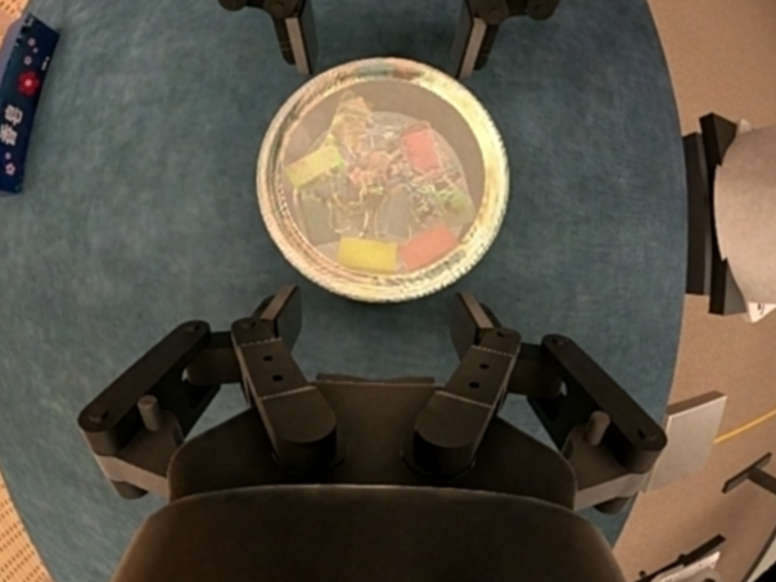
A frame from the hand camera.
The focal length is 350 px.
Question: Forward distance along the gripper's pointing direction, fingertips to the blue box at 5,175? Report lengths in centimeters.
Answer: Approx. 3.5 centimeters.

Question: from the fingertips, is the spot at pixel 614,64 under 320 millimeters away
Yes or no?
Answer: yes

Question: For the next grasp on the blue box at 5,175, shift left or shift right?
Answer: Left, as far as I can tell.

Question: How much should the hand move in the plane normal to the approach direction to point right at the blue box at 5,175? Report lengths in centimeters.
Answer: Move the gripper 31.0 centimeters to the left and 8.4 centimeters up.

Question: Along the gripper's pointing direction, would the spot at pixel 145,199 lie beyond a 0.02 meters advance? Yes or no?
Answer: yes

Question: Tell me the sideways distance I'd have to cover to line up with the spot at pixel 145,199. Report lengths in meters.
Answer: Just about 0.150 meters to the left.

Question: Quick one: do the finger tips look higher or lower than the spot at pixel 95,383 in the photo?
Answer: The finger tips are higher in the photo.

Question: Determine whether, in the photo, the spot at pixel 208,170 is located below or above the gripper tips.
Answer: The spot at pixel 208,170 appears above the gripper tips in the photo.

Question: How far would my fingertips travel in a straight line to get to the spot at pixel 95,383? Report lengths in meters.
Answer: It's 0.225 meters.

